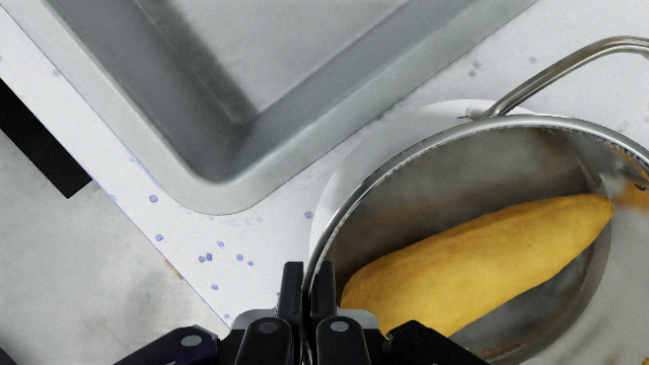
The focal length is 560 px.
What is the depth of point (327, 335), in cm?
13.8
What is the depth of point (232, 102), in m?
0.288
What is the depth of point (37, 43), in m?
0.213
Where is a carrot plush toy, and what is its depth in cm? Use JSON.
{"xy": [494, 254], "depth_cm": 20.1}
